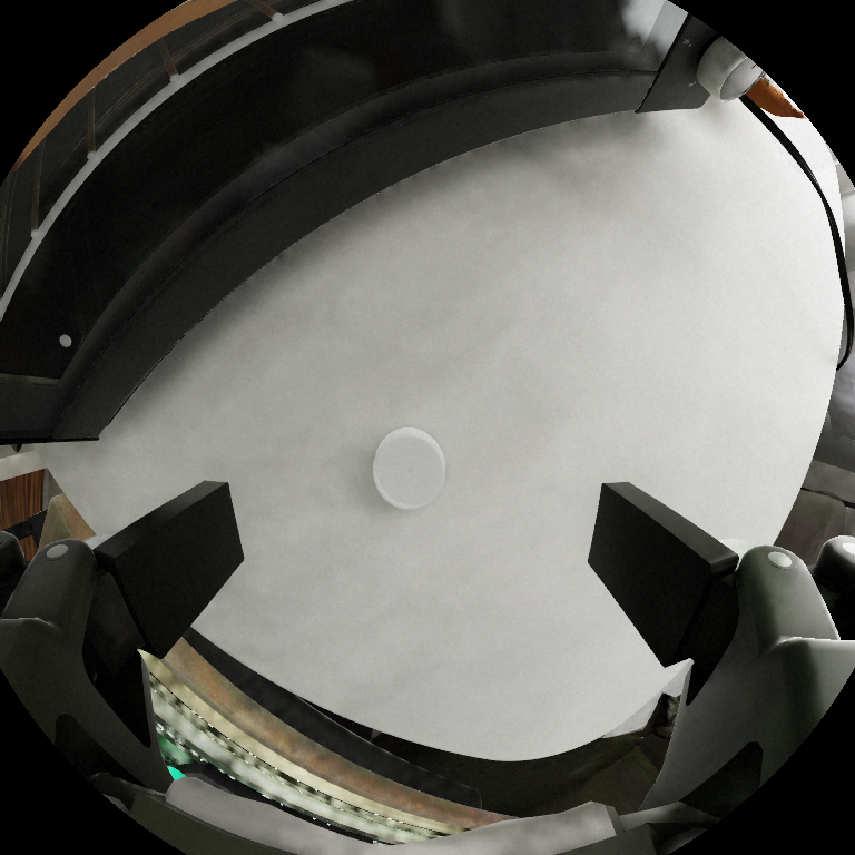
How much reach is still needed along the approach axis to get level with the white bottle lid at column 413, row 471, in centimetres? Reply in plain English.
In the pointing direction, the distance still to close between the jaws and the white bottle lid at column 413, row 471 is 3.3 cm.
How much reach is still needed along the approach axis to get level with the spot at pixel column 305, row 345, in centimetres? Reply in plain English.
In the pointing direction, the distance still to close between the jaws and the spot at pixel column 305, row 345 is 4.5 cm.
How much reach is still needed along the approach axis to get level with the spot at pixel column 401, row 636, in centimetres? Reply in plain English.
In the pointing direction, the distance still to close between the jaws and the spot at pixel column 401, row 636 is 3.7 cm.
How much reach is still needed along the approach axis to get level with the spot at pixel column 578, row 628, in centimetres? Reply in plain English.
In the pointing direction, the distance still to close between the jaws and the spot at pixel column 578, row 628 is 3.7 cm.
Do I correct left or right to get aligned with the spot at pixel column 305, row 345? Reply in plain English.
The spot at pixel column 305, row 345 is positioned to the gripper's left.
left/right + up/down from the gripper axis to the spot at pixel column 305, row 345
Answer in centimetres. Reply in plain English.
In the gripper frame, pointing the fingers straight at the spot at pixel column 305, row 345 calls for a shift of 4.3 cm left and 4.4 cm up.
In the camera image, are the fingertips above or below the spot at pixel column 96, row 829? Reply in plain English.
In the camera image, the fingertips are above the spot at pixel column 96, row 829.
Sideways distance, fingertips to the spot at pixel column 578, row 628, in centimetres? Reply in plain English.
I need to move sideways to line up with the spot at pixel column 578, row 628, and the move is 7.8 cm right.
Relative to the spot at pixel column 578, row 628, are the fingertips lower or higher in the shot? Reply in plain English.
In the shot, the fingertips appear higher than the spot at pixel column 578, row 628.
